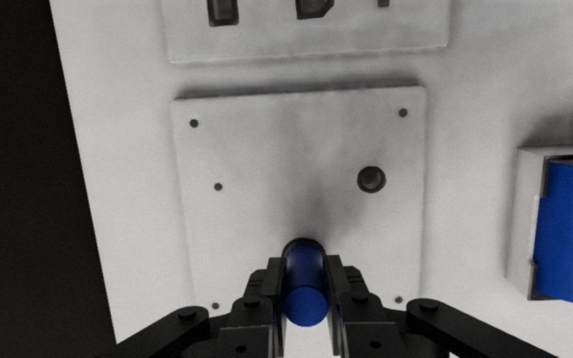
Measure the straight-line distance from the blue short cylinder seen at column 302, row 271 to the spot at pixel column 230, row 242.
Approximately 1.9 inches.
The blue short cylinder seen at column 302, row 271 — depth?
Approximately 5.5 inches.
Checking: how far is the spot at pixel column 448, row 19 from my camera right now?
Approximately 5.8 inches.
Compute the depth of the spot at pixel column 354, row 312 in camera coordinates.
Approximately 4.1 inches.
